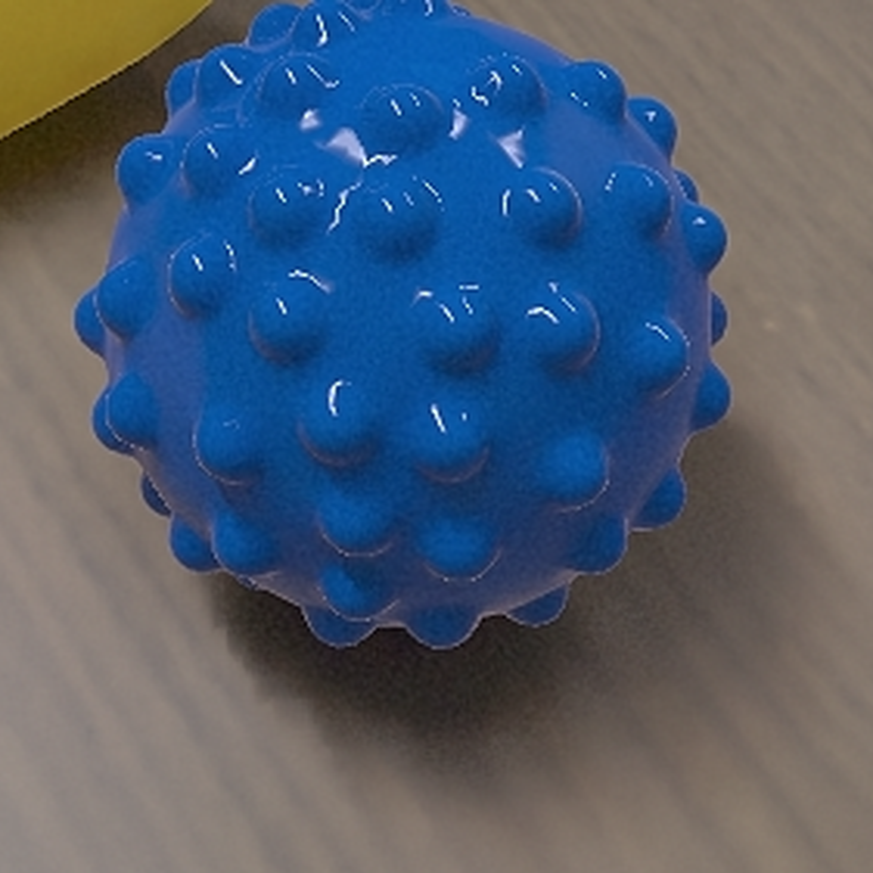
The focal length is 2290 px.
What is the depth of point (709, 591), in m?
0.239
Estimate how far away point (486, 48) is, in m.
0.203
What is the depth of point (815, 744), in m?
0.229
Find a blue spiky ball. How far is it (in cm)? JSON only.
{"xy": [386, 355], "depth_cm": 19.1}
